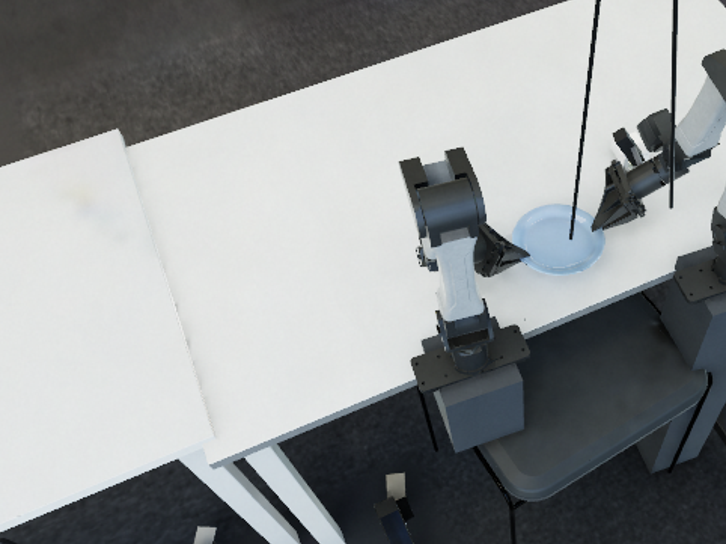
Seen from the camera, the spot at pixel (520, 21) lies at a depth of 6 ft.
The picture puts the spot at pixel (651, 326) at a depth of 5 ft.
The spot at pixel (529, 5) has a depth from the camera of 10 ft.
